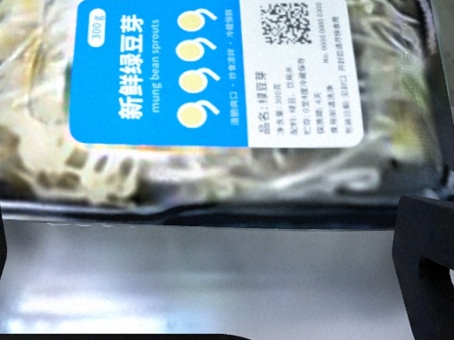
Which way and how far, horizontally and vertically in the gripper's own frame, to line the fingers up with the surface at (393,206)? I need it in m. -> right: 0.065, down: 0.035
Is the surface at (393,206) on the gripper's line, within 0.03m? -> no
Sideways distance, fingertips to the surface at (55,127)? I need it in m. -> left: 0.050
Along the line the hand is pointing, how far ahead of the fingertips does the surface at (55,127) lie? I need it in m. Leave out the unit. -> 0.081
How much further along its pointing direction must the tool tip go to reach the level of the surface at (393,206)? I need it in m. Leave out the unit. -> 0.074
